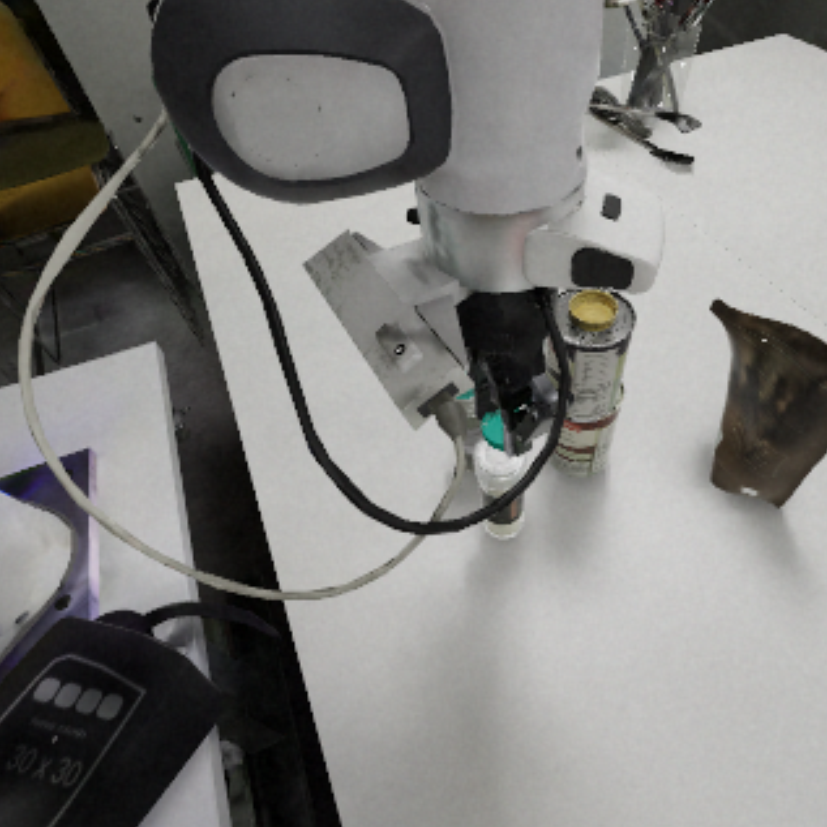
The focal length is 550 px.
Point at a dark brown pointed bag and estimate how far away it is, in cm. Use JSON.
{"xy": [817, 387], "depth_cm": 45.6}
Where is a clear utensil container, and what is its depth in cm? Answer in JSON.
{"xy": [656, 74], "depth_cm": 105.2}
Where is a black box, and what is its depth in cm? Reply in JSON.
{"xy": [56, 736], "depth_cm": 39.5}
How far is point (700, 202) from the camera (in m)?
0.951
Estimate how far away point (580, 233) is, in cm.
26.4
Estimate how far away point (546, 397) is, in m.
0.342
